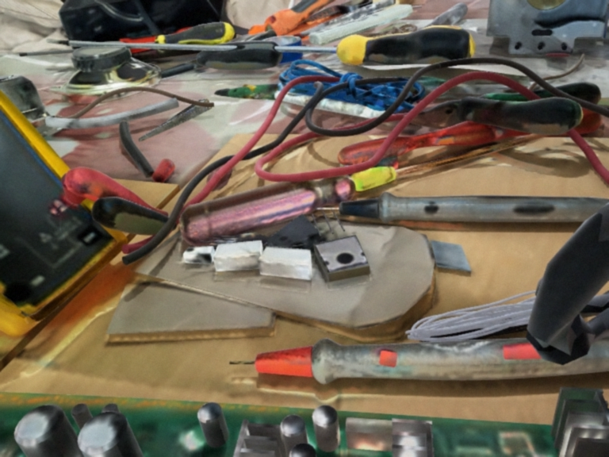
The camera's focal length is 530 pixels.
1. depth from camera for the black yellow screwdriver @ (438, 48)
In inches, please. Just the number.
18.1
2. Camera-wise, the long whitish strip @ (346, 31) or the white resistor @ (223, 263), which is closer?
white resistor
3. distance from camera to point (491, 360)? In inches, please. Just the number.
7.2
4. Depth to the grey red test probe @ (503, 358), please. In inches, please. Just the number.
7.2
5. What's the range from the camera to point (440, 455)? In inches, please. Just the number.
5.7
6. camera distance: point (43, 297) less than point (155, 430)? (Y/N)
N
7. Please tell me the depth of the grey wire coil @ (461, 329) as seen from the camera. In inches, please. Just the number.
8.1
